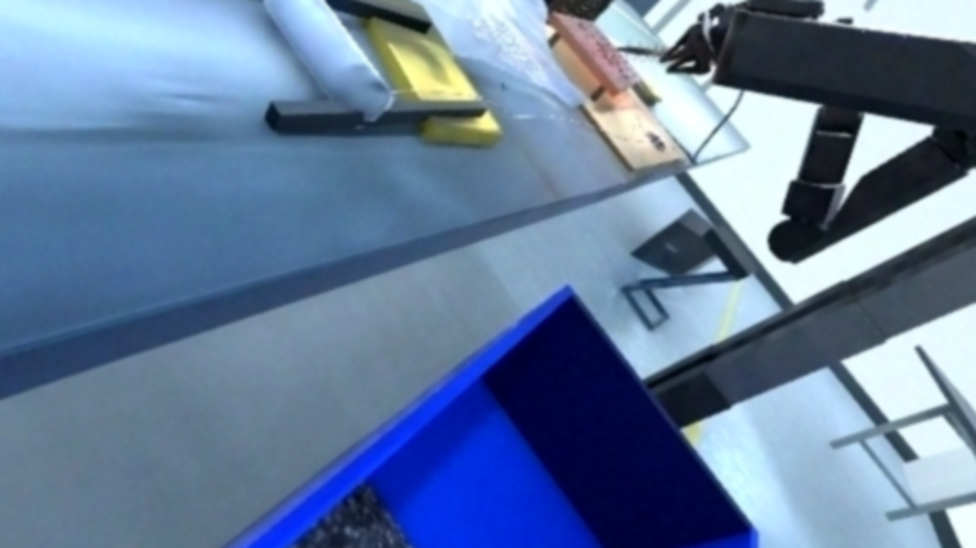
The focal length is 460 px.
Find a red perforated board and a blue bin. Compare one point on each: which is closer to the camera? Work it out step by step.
Red perforated board: at (584, 36), depth ≈ 72.9 cm
Blue bin: at (497, 505), depth ≈ 62.4 cm
Compare the depths: 62.4 < 72.9
Closer to the camera: blue bin
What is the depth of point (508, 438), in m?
0.704
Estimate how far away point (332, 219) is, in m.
0.226
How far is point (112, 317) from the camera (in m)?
0.142
